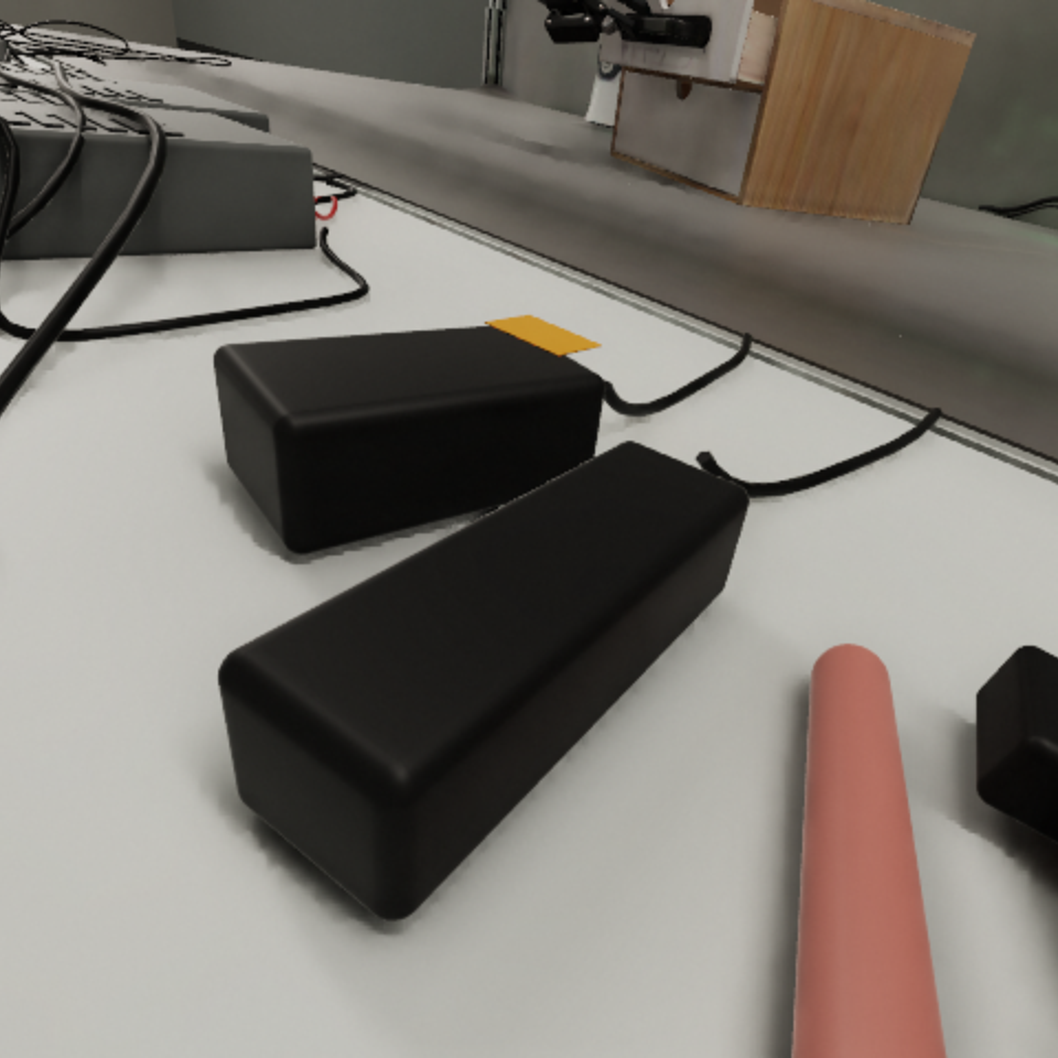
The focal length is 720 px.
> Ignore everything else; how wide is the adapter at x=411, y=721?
around 4.2cm
